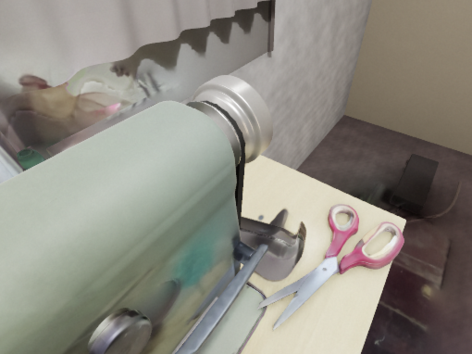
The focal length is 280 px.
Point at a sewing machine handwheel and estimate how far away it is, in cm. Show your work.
Location: (260, 130)
Edge pixels: (208, 81), (263, 151)
Size in pixels = √((263 − 208)² + (151 − 81)²) = 89 px
True size ≈ 7.8 cm
Distance from the camera = focal length × true size / size in pixels = 280 × 7.8 / 89 = 24.5 cm
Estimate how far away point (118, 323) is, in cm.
16.3
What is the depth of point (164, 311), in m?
0.219
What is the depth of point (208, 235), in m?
0.231
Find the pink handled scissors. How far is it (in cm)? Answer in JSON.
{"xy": [312, 281], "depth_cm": 33.7}
